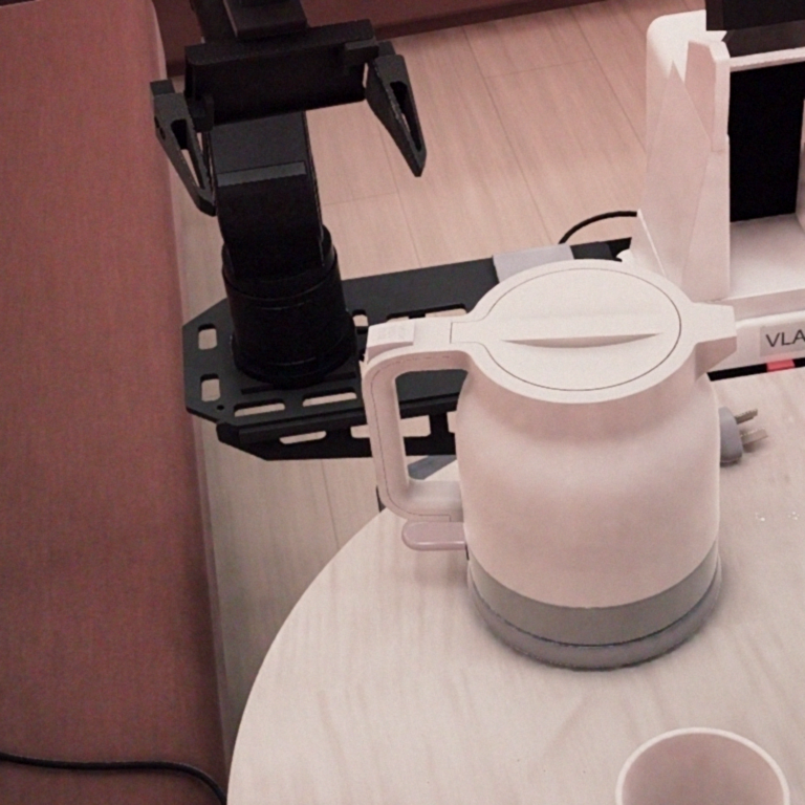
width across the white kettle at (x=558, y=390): 18.4 centimetres
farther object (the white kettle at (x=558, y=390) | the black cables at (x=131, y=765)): the black cables
